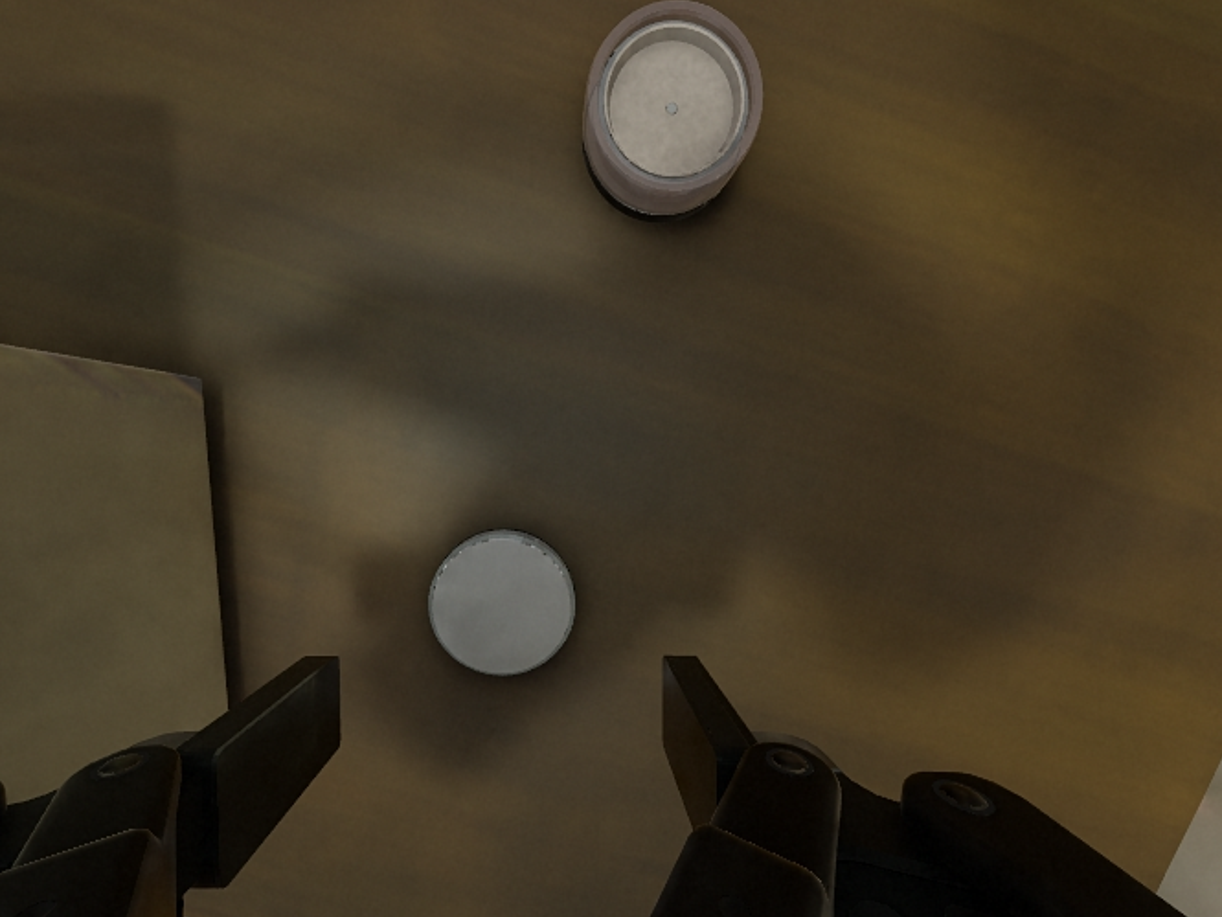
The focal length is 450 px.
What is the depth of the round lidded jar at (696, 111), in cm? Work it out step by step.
Physical size ≈ 5.8 cm
Edge pixels: (584, 111), (762, 111)
Size in the image = 762 − 584 = 178 px
Depth = focal length × physical size ÷ size in the image = 450 × 5.8 ÷ 178 = 14.7 cm
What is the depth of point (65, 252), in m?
0.168
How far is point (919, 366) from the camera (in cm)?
18.0
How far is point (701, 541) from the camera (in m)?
0.186
